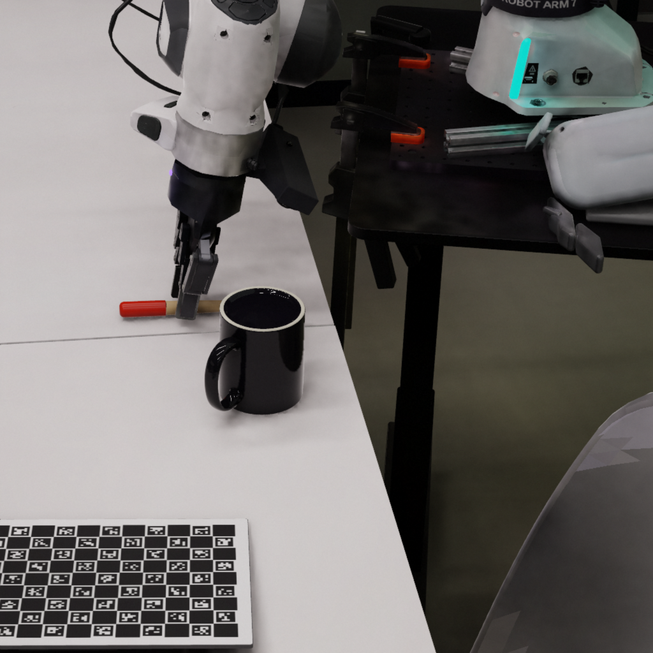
**Question:** What distance separates the spot at pixel [615, 106] from the camera?
**Answer:** 231cm

**Question:** What depth would a depth sensor at the camera report for the white rounded block at [578, 152]?
**Answer:** 219cm

**Question:** Does the spot at pixel [298, 225] lie beyond 100cm of the camera?
**Answer:** Yes

**Question:** Distance, the spot at pixel [498, 189] to the black mug at [268, 375]?
**Answer:** 47cm

**Question:** How much distance separates the camera from the spot at pixel [328, 335]?
**Answer:** 208cm

**Question:** How far is the black mug at [268, 375] from where the picture was taken?
**Answer:** 193cm

**Question:** Range to the spot at pixel [129, 602]?
**Answer:** 168cm

